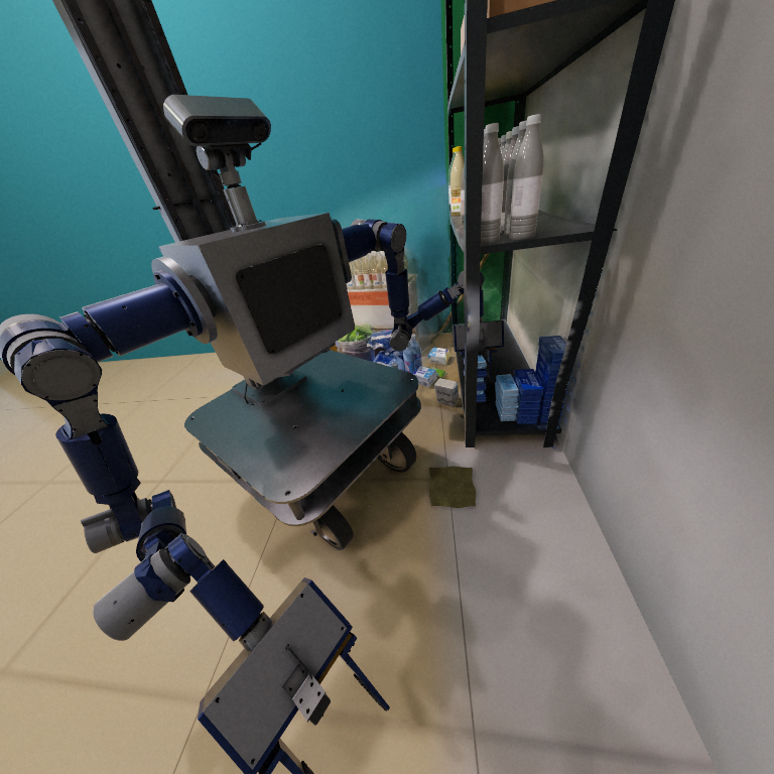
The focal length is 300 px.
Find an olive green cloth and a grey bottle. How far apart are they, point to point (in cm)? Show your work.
Olive green cloth: pixel (457, 481), depth ≈ 98.0 cm
Grey bottle: pixel (534, 161), depth ≈ 61.6 cm
Gap in the image plane ≈ 77.8 cm
Depth gap = 98.0 - 61.6 = 36.4 cm
Straight-line distance = √(gap in the image plane² + depth gap²) = √(77.8² + 36.4²) = 85.9 cm
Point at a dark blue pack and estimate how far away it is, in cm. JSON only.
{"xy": [530, 380], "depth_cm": 98.8}
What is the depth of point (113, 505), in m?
0.498
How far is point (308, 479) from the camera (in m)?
0.631
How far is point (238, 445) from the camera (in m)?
0.751
